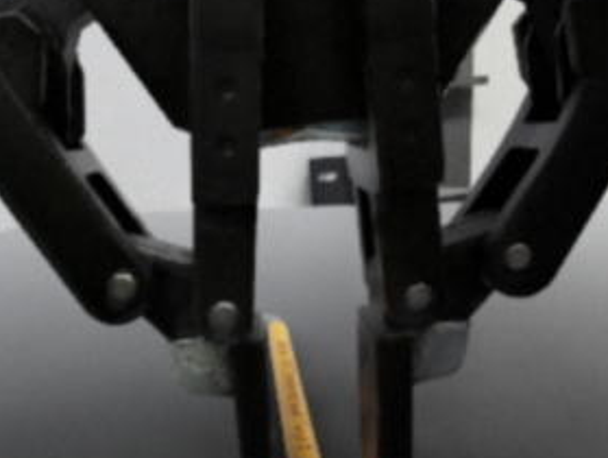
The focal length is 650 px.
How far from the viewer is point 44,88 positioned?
0.112 meters

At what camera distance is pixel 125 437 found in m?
0.177

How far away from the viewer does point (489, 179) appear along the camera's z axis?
140 mm

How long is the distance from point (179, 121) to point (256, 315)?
4.5 cm

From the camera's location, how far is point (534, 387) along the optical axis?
0.204 m

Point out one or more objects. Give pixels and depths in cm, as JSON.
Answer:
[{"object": "orange hex key", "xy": [299, 432], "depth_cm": 16.0}]

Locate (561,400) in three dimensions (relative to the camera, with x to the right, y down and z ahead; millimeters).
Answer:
(75, 51, 194)

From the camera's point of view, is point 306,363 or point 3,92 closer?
point 3,92

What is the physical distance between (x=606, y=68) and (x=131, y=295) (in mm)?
90

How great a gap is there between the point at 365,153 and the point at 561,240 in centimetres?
3.9

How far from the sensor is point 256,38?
10.7 centimetres

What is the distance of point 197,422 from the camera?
0.185m

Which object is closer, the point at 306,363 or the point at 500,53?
the point at 306,363

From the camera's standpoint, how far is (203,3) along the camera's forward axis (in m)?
0.106

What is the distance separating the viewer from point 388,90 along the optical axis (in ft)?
0.363

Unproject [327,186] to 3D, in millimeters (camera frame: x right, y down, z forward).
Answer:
(39, -69, 1186)
